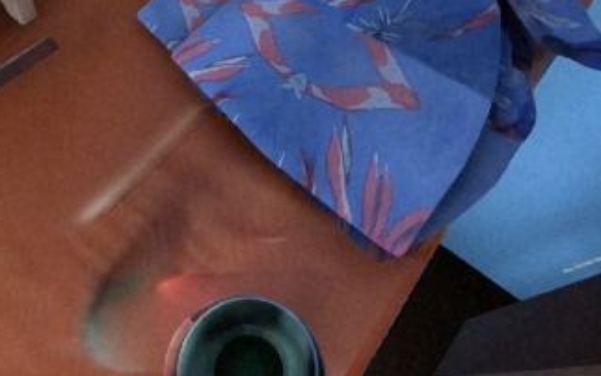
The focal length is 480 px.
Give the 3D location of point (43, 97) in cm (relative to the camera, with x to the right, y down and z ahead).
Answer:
(-12.8, -4.5, 22.0)

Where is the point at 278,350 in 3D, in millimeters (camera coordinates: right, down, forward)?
(-5, 28, 85)

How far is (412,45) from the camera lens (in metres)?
0.23

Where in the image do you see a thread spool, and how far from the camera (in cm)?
(240, 349), 8.6 cm

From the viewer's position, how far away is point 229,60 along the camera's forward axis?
0.22m

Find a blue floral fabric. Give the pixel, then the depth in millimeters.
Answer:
(423, 105), 221 millimeters

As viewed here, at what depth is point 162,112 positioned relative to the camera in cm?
22.3

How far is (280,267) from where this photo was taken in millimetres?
200

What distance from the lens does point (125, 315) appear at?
0.19 m

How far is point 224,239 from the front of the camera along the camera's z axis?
7.95 inches

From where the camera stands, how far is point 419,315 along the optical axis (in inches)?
35.74

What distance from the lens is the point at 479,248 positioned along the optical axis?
34.98 inches

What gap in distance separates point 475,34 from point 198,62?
137 mm
